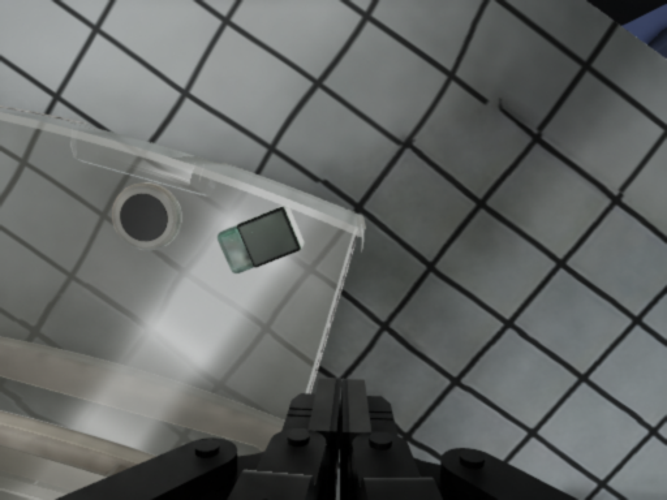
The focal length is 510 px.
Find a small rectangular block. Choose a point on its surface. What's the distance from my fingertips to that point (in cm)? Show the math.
Where the fingertips would meet: at (340, 419), depth ≈ 14.7 cm
Small rectangular block: at (233, 241), depth ≈ 21.4 cm
Ahead = object depth − fingertip depth = 21.4 − 14.7 = 6.7 cm
Right of the fingertips ≈ -4.4 cm
Down from the fingertips ≈ -5.2 cm
Total distance = √(ahead² + right² + down²) = √(6.7² + (-4.4)² + (-5.2)²) = 9.6 cm
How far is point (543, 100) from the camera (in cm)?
23.3
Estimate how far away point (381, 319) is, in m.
0.25
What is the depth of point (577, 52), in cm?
22.9
